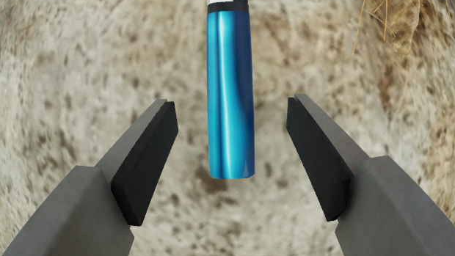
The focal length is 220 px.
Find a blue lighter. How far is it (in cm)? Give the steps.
Pixel: (238, 111)
Opposite edges: (207, 80), (253, 79)
Apparent size = sqrt((253 - 207)^2 + (80 - 79)^2) = 46 px
Real size: about 1.7 cm
Distance = focal length * real size / apparent size = 220 * 1.7 / 46 = 8.1 cm
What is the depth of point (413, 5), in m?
0.073
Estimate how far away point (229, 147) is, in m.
0.080
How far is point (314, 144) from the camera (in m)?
0.051
